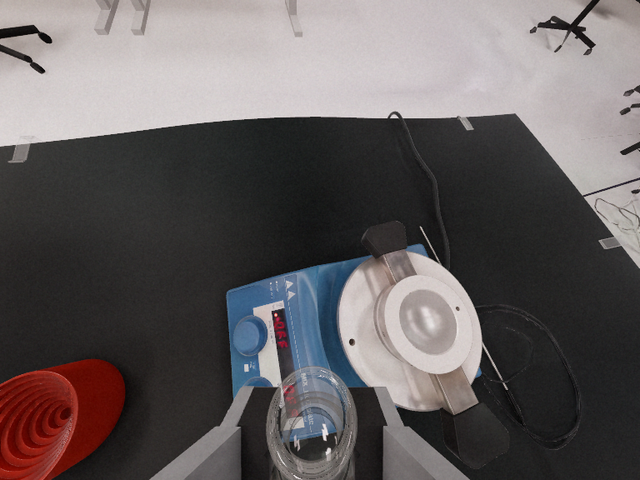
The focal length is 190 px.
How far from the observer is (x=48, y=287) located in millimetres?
250

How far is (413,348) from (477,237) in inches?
11.57

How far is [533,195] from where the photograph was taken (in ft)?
1.276

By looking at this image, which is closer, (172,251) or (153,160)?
(172,251)

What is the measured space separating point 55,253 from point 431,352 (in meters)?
0.480

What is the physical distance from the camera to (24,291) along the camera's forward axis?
0.246 m

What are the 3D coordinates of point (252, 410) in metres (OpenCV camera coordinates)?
(-0.021, 0.054, 0.061)

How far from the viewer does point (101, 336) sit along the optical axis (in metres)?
0.236

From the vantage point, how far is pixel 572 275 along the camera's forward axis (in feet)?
1.079

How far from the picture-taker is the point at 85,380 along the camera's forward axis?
19.1 centimetres

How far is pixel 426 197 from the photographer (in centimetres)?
36.2

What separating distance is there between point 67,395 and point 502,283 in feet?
1.876

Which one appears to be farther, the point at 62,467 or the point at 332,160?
the point at 332,160

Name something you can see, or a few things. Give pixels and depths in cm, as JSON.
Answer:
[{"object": "silver metal heating block", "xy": [426, 320], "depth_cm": 18.4}]

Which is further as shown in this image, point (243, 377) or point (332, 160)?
point (332, 160)

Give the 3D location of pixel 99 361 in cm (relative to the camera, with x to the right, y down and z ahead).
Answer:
(-25.7, 14.2, 22.3)

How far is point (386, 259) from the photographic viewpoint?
0.600 feet

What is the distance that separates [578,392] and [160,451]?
0.522 m
